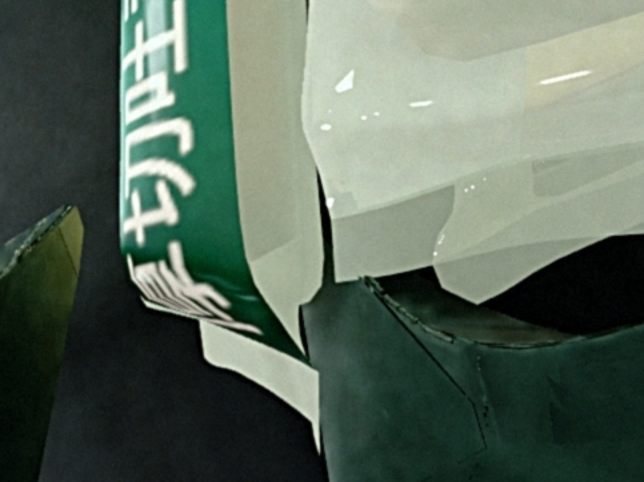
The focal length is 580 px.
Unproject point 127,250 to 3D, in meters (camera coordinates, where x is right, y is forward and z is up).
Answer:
(-0.031, 0.086, -0.002)

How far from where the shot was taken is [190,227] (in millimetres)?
79

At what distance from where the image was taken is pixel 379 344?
3.68 inches

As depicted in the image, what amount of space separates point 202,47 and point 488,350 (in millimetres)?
54

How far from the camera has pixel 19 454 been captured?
10.1 cm

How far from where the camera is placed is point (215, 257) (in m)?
0.08

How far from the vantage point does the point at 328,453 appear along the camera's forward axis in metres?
0.13

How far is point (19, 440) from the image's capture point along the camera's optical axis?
0.329ft

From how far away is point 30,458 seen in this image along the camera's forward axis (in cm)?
10.7

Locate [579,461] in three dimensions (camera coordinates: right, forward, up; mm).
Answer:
(18, 51, -17)

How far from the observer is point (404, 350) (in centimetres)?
8.4

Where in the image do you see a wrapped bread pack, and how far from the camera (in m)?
(199,212), 0.079 m
